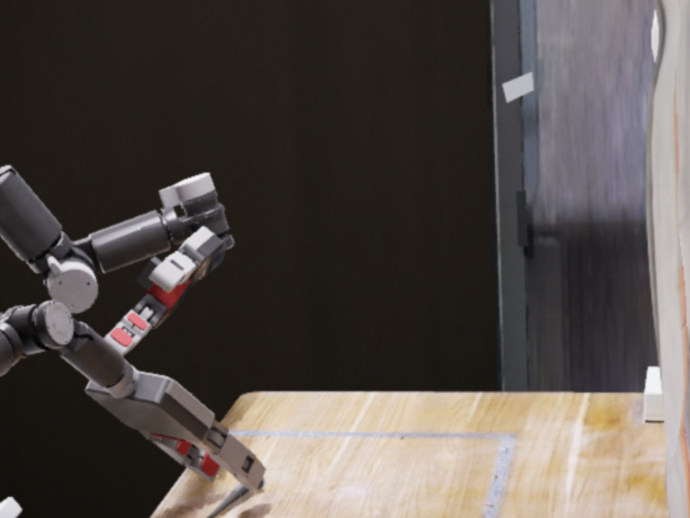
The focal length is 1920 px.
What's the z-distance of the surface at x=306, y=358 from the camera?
About 4.41 m
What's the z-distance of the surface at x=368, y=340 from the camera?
About 4.40 m
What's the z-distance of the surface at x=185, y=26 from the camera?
About 4.29 m
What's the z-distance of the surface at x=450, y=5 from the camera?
About 4.20 m
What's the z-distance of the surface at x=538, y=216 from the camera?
About 4.33 m
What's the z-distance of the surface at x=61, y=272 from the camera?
About 2.89 m
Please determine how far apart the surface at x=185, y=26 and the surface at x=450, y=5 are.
About 0.59 m
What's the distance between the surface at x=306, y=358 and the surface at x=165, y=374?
About 0.34 m
